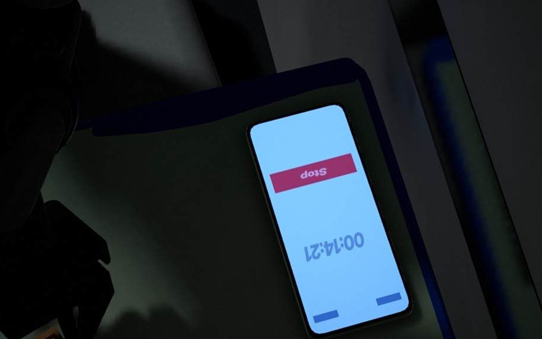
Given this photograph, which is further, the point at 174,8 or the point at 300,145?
the point at 174,8

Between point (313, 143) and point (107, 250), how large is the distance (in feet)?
0.642

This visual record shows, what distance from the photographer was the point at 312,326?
860 millimetres

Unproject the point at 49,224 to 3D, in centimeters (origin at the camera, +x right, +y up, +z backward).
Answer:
(-12.9, -3.2, -76.8)

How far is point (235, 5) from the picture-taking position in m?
1.799

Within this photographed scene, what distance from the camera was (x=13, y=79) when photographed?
2.288 feet

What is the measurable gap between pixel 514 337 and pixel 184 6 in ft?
2.959

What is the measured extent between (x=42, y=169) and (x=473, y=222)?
0.274 m

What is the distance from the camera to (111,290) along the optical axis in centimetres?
79.3

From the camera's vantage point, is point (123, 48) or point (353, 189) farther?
point (123, 48)

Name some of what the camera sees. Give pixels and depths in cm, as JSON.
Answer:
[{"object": "black phone", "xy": [311, 225], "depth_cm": 88.9}]

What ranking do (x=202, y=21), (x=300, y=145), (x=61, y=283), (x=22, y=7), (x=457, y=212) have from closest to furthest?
(x=22, y=7), (x=61, y=283), (x=457, y=212), (x=300, y=145), (x=202, y=21)

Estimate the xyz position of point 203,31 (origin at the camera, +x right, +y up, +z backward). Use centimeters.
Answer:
(-9.1, 18.7, -178.2)

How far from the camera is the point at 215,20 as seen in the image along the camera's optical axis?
1.789 meters

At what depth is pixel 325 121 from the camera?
920 millimetres

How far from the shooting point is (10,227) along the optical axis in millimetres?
727

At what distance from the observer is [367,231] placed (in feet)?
2.911

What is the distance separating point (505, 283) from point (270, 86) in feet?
0.822
